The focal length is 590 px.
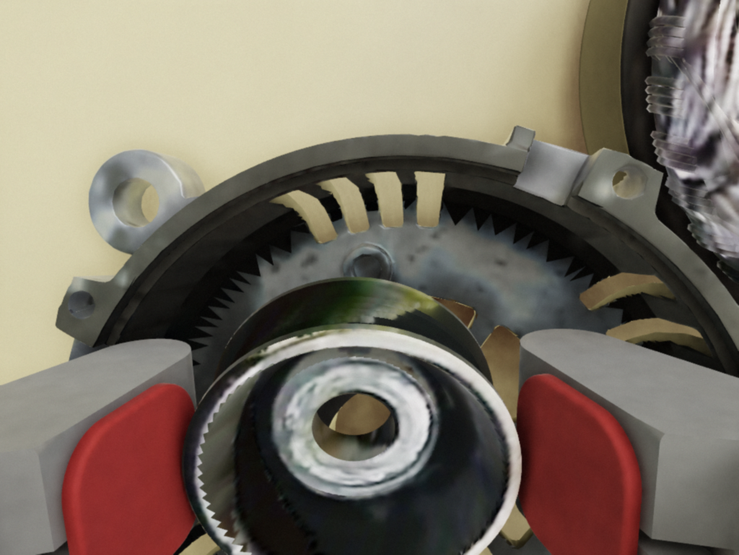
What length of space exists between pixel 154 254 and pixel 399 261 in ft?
0.188

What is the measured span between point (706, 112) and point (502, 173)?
3.6cm

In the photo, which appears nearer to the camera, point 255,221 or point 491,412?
point 491,412

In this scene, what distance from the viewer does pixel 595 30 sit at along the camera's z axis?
0.130 metres

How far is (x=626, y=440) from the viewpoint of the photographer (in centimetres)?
8.3

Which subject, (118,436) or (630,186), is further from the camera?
(630,186)

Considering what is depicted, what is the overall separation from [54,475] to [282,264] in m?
0.076

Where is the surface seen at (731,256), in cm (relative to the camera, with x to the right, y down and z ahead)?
(7.1, -0.4, 11.6)

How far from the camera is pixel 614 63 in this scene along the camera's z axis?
12.0cm

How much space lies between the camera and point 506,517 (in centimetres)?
11.1

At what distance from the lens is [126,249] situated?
5.07 inches

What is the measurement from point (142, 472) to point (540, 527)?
6.9 cm

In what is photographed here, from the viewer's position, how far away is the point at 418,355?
0.097 metres

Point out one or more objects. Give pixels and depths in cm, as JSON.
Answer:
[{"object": "black pulley", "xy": [265, 483], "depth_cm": 12.3}]

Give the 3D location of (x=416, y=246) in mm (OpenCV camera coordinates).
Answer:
(11, -8, 144)

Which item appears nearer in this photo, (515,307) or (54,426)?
(54,426)

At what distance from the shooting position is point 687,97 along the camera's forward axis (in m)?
0.106

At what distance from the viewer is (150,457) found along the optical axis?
0.098 m
